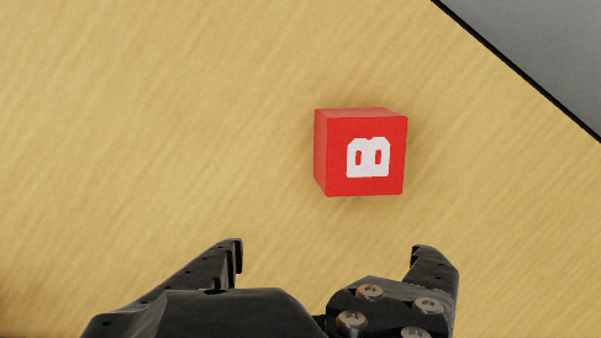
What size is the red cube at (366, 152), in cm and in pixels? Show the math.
Actual span ~ 3.7 cm
Endpoints: (313, 152), (406, 152)
Span in the image = 406 - 313 = 93 px
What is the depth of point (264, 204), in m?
0.212
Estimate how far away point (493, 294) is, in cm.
23.4
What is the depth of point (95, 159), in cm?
20.0
